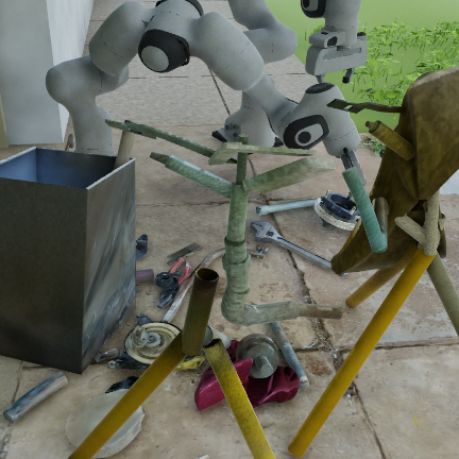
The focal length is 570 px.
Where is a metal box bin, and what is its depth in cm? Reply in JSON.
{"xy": [78, 250], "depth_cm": 98.9}
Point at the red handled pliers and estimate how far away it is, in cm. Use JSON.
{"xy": [166, 300], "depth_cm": 127.0}
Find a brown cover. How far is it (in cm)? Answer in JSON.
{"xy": [454, 112], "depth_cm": 72.7}
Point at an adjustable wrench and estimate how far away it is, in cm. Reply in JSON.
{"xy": [269, 237], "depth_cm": 147.3}
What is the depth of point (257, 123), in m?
1.916
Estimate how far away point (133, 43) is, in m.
1.347
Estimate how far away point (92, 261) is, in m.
1.023
